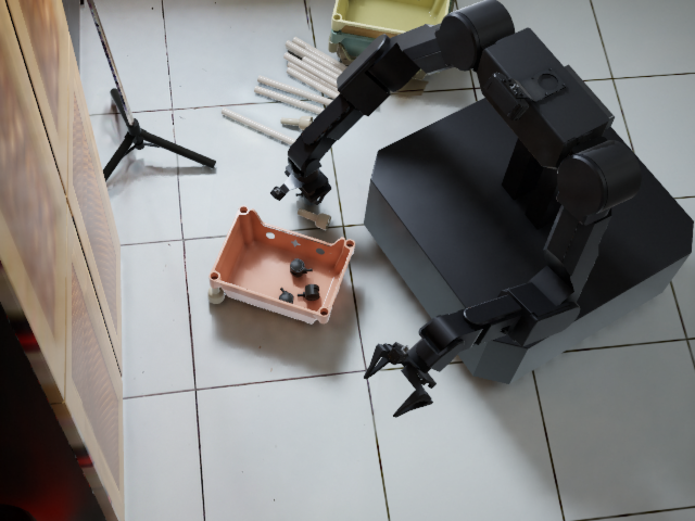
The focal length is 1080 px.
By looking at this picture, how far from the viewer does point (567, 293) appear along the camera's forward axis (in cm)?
225.1

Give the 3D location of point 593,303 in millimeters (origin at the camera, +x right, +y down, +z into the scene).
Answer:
(555, 97, 2429)

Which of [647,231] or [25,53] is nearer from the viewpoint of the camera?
[25,53]

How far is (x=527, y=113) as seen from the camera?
2.067m

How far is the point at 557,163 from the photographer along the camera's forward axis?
2061 mm

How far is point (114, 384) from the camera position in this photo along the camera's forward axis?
90.70 inches

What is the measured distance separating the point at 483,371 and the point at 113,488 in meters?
0.893

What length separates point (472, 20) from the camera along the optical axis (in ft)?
6.972

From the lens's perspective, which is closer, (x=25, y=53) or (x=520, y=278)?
(x=25, y=53)

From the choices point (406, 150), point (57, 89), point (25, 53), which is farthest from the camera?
point (406, 150)

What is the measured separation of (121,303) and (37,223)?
41.67 inches

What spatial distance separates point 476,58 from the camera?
2.137 meters

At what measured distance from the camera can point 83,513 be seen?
2.102m

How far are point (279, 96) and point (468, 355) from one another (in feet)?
3.022

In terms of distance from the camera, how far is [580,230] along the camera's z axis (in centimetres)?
208.5

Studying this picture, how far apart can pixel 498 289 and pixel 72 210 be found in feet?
3.362

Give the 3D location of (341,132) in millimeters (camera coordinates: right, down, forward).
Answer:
(-14, -307, 2593)
